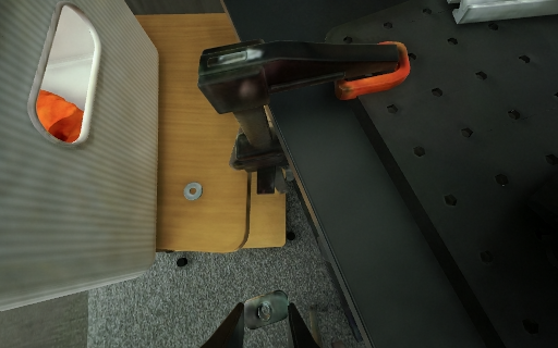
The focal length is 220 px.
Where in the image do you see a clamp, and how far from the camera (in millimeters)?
(233,77), 91 millimeters

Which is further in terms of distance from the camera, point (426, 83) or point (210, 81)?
point (426, 83)

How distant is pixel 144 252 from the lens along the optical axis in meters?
0.195

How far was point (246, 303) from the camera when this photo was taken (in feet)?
0.300

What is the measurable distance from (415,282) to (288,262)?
2.597 feet

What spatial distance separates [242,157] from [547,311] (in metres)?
0.170

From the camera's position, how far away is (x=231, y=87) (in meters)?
0.095

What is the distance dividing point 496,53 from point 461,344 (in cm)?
14.4

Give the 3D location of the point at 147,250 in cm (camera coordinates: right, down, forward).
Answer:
(-11.8, 6.9, 20.0)

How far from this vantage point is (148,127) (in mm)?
230

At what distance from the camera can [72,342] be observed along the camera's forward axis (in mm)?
809

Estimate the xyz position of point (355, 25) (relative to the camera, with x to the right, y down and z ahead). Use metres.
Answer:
(0.046, -0.088, 0.132)

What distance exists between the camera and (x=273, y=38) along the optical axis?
150 millimetres

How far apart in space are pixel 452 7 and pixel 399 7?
30 millimetres

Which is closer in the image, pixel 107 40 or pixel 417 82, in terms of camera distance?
pixel 417 82

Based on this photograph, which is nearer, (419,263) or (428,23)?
(419,263)

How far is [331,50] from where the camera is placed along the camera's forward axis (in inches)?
3.99

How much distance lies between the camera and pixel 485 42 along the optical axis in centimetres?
12.1
